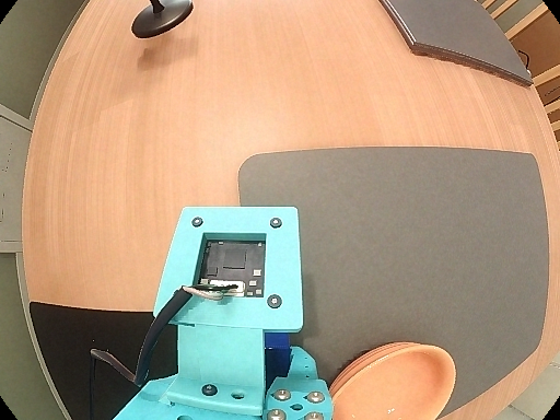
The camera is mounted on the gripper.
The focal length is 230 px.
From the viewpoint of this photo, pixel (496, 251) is 6.2 in away.
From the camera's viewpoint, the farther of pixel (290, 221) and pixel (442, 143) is pixel (442, 143).
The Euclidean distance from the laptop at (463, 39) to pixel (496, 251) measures 10.6 in.
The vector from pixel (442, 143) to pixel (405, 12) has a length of 7.0 in.
